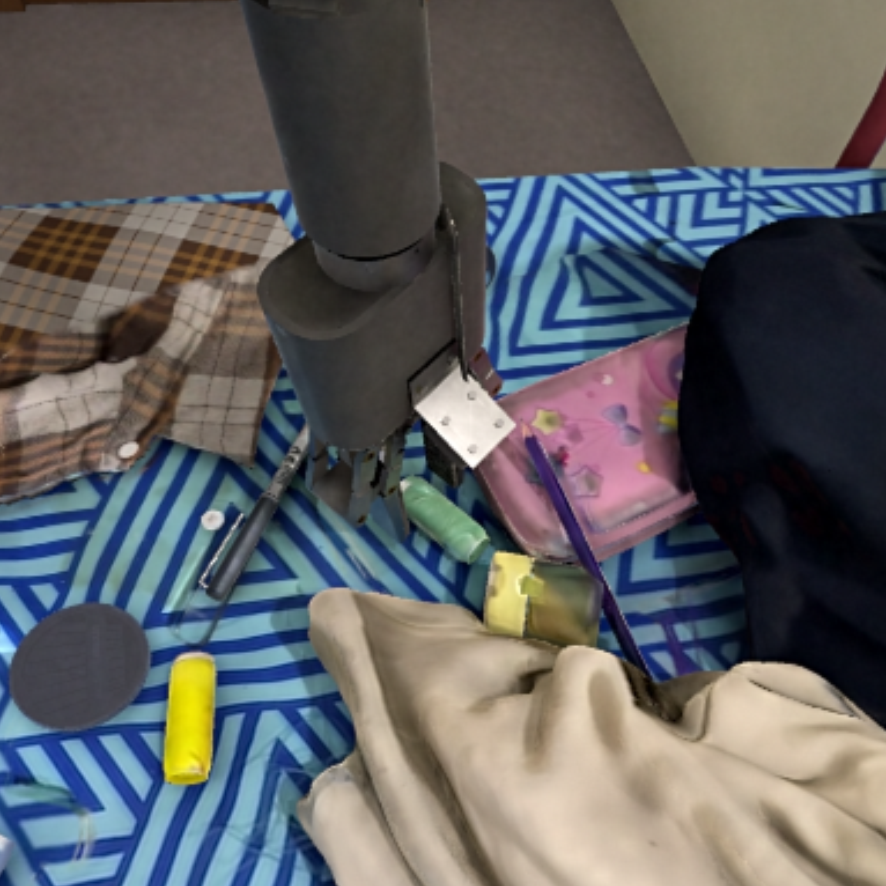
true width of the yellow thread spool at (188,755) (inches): 0.8
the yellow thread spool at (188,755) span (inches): 2.3
